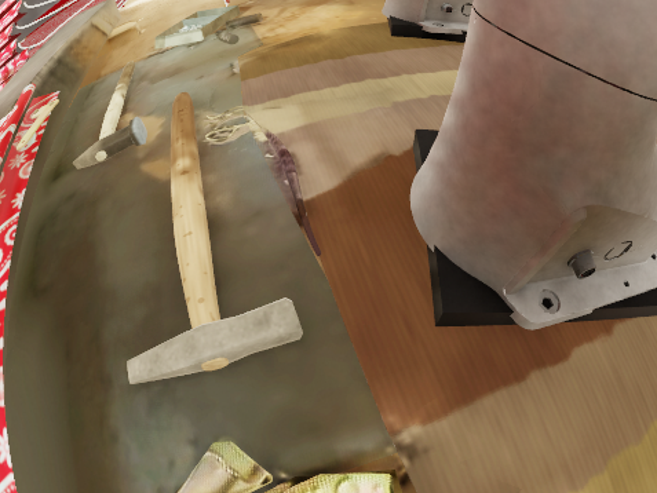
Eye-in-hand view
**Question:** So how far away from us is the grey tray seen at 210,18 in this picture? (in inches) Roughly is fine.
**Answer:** Its depth is about 22 inches.

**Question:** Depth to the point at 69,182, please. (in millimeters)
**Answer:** 329 millimeters from the camera.

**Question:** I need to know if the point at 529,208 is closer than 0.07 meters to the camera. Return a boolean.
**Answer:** false

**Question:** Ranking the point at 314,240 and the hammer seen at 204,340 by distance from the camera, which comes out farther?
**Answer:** The more distant is the point at 314,240.

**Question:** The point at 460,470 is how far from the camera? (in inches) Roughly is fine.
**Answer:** Maybe 6 inches.

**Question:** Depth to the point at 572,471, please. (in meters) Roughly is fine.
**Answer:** Its depth is about 0.14 meters.

